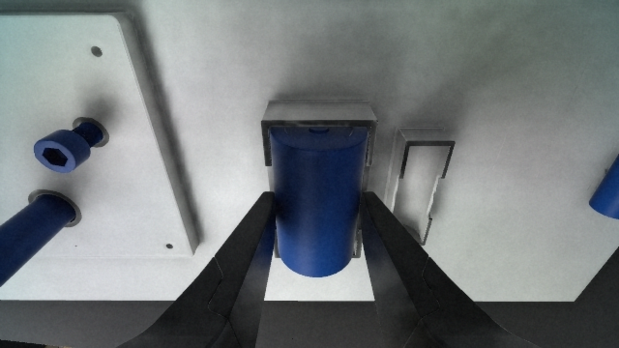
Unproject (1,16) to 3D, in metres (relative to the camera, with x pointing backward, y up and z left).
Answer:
(-0.089, 0.049, 0.096)

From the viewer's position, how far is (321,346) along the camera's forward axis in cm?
22.2

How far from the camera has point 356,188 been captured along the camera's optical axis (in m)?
0.098

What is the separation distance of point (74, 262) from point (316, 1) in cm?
18.5

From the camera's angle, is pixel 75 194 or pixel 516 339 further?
pixel 75 194

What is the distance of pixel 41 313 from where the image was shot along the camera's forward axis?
20.1 centimetres

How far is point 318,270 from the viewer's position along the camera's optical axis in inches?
4.36

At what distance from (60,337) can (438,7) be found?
318 millimetres

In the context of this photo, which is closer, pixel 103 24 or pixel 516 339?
pixel 516 339

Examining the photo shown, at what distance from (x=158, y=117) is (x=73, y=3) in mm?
43

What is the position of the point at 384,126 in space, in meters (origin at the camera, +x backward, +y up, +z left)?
(-0.116, 0.019, -0.031)

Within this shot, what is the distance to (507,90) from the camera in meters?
0.108

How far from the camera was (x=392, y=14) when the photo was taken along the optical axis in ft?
0.312

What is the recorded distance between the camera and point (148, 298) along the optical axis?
179 mm

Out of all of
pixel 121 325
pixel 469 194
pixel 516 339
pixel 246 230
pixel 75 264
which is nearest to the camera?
pixel 516 339

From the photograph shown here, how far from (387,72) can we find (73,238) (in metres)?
0.163

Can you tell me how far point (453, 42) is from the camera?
9.9cm
